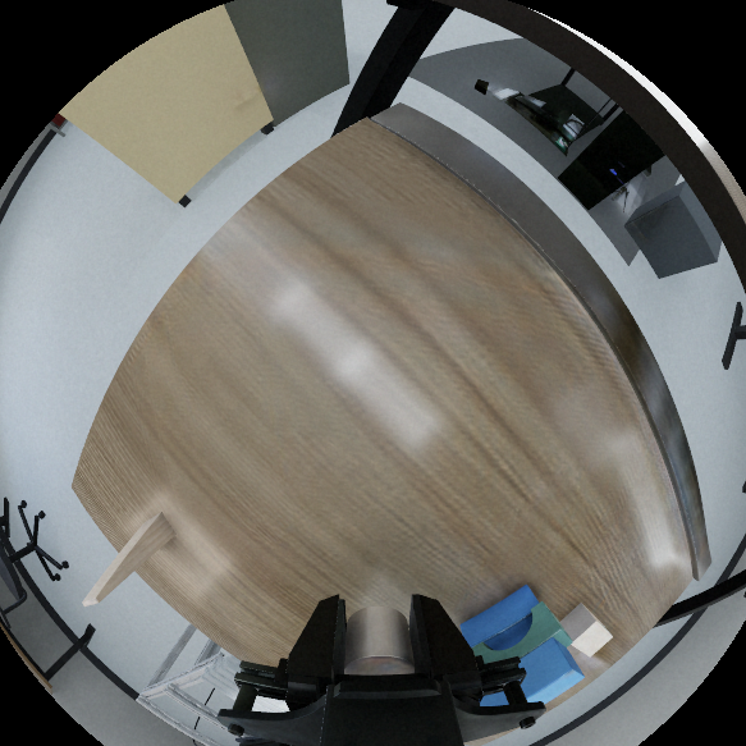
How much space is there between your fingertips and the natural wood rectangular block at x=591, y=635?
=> about 218 mm
